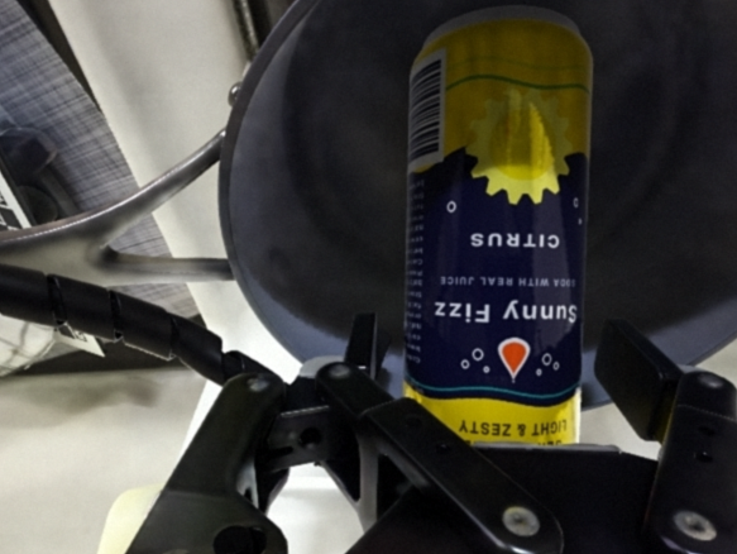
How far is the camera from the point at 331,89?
19.0 cm

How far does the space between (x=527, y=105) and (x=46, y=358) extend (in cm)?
69.0

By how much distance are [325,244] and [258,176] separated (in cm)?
6.3

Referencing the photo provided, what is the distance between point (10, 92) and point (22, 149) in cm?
4.4

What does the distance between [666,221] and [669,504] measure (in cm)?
15.4

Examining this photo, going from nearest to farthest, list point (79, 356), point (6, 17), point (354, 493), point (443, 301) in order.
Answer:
point (354, 493) → point (443, 301) → point (6, 17) → point (79, 356)

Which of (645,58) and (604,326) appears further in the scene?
(645,58)

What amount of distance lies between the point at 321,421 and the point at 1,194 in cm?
41.0

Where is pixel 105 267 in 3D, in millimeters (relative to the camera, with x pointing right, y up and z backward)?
(-74, 2, -138)

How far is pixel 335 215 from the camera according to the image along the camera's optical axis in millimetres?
224

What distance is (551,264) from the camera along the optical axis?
0.132m

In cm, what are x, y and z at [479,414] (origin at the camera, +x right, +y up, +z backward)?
(3.1, -3.8, -13.1)

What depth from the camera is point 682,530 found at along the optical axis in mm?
66

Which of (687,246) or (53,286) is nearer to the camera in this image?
(53,286)

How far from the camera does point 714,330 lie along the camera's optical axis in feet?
0.514

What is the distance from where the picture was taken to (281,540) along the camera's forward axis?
7.0cm

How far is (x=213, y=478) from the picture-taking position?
0.082 m

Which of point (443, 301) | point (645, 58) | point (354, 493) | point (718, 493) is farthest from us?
point (645, 58)

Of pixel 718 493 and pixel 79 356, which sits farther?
pixel 79 356

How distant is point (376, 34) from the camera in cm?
17.7

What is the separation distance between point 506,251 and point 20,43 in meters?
0.429

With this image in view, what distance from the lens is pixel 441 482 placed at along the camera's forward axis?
7.5 centimetres

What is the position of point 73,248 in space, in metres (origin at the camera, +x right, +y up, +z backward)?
(-0.079, 0.007, -0.132)
